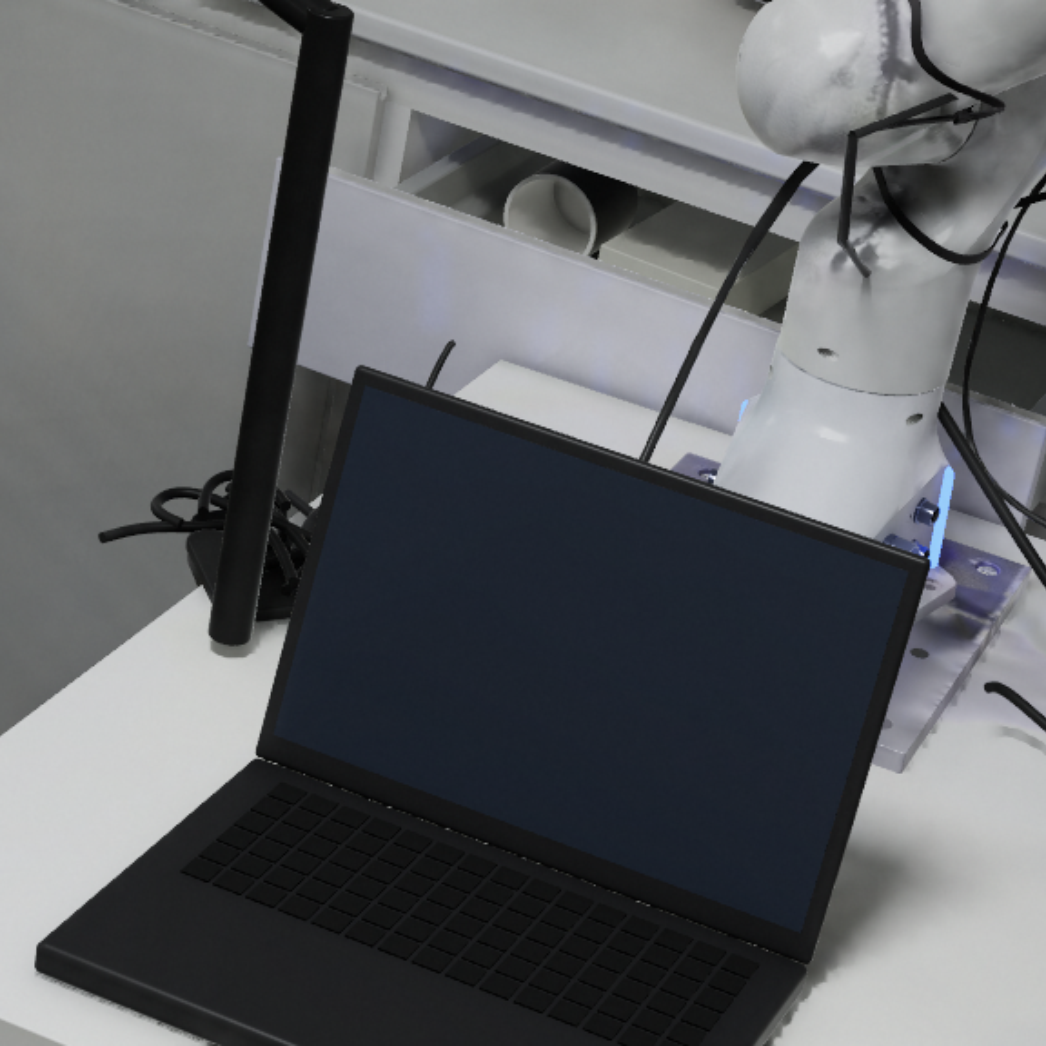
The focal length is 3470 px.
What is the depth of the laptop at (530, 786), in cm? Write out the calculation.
Physical size ≈ 32.8 cm
Opposite edges: (268, 697), (833, 890)
Apparent size = √((833 − 268)² + (890 − 697)²) = 597 px
Distance from the camera = focal length × physical size ÷ apparent size = 3470 × 32.8 ÷ 597 = 190.6 cm
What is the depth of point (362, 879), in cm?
180.3
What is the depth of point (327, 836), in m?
1.83
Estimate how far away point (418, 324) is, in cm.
250.9
